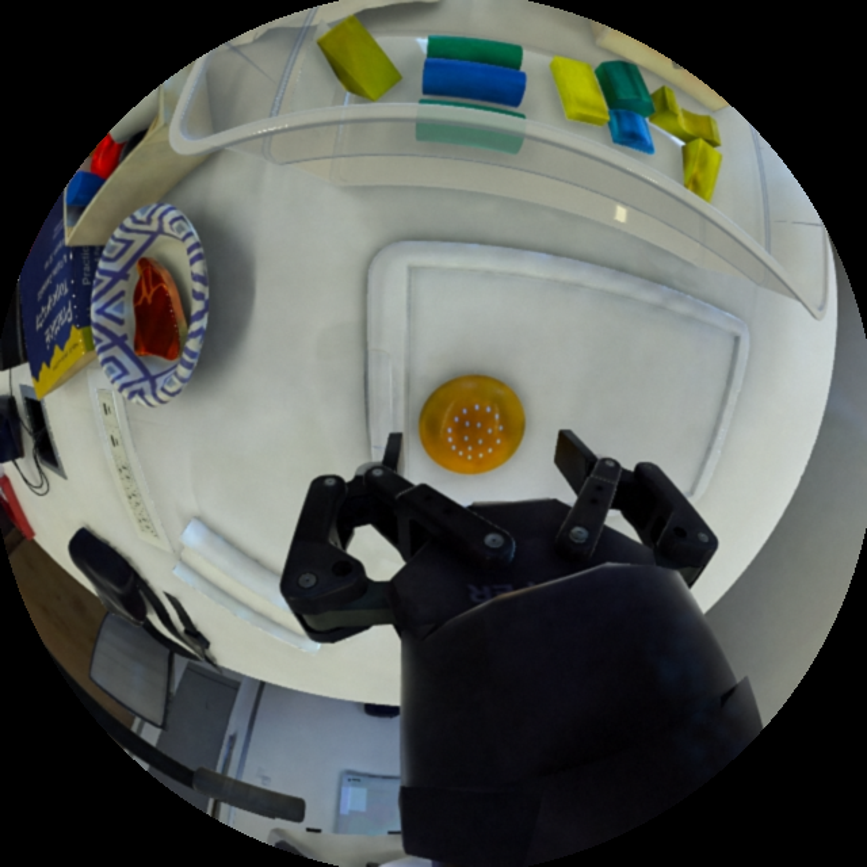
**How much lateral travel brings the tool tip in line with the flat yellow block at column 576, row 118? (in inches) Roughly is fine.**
3in right.

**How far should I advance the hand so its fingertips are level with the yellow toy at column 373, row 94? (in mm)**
26mm from the fingertips.

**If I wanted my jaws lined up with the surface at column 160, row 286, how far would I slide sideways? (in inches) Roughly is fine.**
Maybe 9in left.

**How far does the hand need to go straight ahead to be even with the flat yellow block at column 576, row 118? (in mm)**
The flat yellow block at column 576, row 118 is 27mm ahead.

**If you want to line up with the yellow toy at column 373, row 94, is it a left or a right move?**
I'd say left.

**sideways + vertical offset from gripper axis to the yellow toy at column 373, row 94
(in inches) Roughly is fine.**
Go 3in left and 9in up.

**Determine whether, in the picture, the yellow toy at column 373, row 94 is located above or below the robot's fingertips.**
The yellow toy at column 373, row 94 appears above the robot's fingertips in the picture.

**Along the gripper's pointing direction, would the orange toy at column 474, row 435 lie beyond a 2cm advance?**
no

